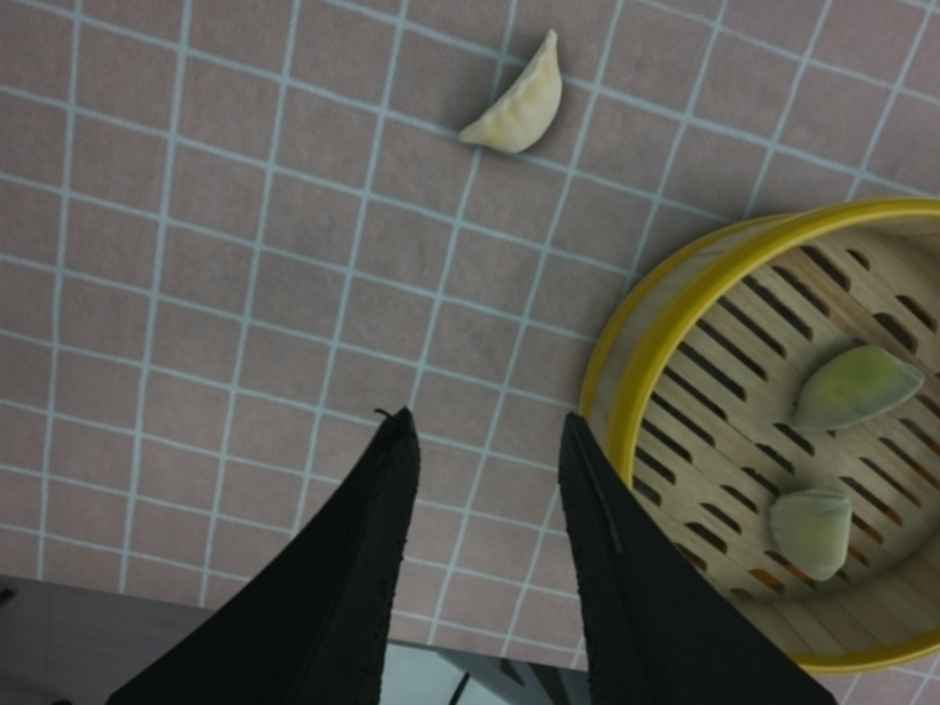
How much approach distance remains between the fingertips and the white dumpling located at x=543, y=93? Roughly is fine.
About 0.14 meters.
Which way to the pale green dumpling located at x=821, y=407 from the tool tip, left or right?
Right.
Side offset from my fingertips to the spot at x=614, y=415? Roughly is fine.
0.05 meters right.
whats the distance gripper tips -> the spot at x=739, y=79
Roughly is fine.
About 0.22 meters.
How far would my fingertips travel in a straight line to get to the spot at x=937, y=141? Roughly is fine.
About 0.28 meters.
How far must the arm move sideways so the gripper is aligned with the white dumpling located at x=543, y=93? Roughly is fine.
0.02 meters right.
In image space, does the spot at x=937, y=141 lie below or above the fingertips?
Above.
